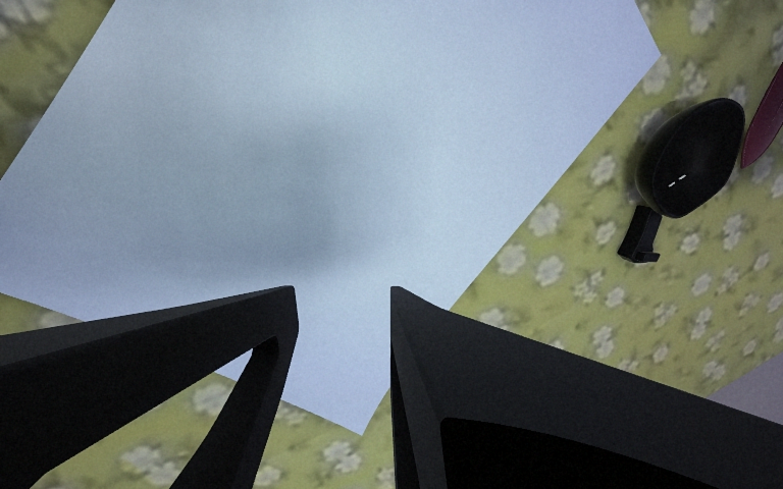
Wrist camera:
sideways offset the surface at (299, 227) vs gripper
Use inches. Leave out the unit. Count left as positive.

+1.3

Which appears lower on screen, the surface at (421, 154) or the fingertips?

The fingertips.

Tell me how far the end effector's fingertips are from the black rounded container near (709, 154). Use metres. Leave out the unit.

0.270

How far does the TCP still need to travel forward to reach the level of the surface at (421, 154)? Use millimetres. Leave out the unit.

94

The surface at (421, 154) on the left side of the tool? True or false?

False.

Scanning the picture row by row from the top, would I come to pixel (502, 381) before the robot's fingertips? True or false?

False.

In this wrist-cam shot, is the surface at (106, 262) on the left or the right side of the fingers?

left

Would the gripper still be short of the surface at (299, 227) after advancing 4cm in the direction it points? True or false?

True.

